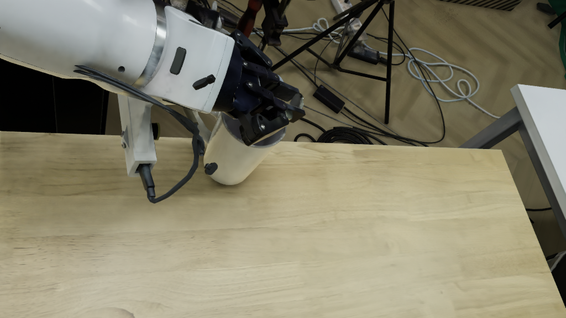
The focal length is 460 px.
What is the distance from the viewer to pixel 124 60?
0.356 m

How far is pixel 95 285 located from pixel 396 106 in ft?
4.980

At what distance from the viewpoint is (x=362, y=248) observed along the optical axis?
685mm

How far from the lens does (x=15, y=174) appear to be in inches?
21.78

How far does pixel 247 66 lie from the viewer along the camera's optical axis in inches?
19.05

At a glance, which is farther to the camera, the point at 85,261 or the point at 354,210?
the point at 354,210

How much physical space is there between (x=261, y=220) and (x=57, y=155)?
0.275 meters

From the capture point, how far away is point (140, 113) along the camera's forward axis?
17.42 inches

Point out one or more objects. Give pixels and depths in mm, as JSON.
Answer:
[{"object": "light stand", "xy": [338, 61], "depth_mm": 1746}, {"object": "black power brick", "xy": [321, 96], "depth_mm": 1688}]

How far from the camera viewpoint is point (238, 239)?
62.0cm

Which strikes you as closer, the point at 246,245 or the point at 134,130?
the point at 134,130

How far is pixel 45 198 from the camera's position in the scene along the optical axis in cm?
55.3

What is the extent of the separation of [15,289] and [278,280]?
30.5 cm

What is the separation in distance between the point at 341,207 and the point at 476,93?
1.616 metres

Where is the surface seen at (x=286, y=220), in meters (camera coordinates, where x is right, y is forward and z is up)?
(0.005, 0.661, -0.087)

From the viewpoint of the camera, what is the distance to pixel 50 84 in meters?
0.977

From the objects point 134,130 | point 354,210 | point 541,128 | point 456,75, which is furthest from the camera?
point 456,75

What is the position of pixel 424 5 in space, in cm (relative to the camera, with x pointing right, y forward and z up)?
(68.0, 223.7, 74.1)
